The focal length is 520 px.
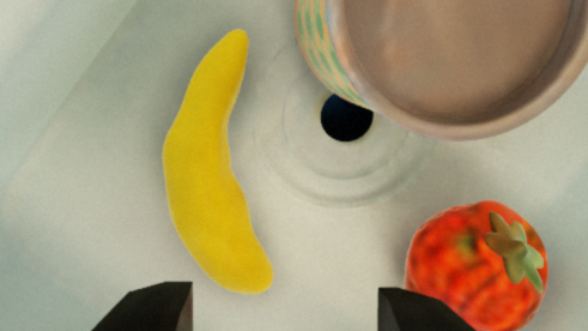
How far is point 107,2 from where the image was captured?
132 millimetres

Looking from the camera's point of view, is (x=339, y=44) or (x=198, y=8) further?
(x=198, y=8)

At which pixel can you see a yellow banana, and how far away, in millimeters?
(218,217), 150 millimeters

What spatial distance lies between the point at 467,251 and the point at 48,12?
0.405 feet

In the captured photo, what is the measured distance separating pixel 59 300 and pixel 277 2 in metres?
0.117

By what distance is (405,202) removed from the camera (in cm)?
18.4

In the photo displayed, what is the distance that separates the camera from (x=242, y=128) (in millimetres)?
171

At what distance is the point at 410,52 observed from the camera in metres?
0.122

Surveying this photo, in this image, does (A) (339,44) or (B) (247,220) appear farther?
(B) (247,220)

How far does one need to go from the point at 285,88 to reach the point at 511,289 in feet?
0.294

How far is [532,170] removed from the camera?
188mm

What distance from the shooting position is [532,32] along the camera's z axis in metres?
0.125

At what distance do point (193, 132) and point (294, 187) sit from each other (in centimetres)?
4.7

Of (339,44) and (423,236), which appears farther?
(423,236)

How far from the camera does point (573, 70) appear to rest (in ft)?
0.394

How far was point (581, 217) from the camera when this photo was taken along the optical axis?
17.5 centimetres

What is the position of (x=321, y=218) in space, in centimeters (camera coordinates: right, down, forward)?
(0.9, 1.8, 18.1)

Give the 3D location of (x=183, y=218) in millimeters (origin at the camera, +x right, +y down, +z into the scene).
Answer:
(-32, 15, 151)
